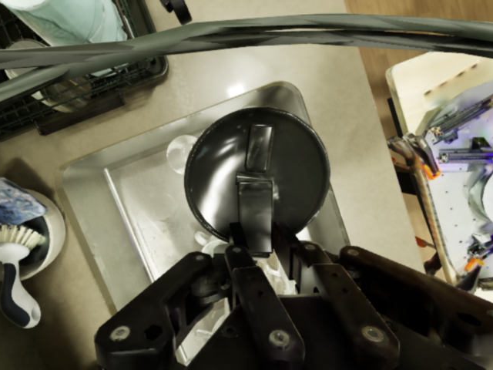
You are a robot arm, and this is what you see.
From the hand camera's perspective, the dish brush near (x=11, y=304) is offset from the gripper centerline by 15 cm down.
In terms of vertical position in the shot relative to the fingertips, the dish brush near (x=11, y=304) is further down.
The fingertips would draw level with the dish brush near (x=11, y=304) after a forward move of 13 cm.
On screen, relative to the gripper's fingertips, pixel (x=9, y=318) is lower.
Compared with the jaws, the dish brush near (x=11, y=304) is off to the left.
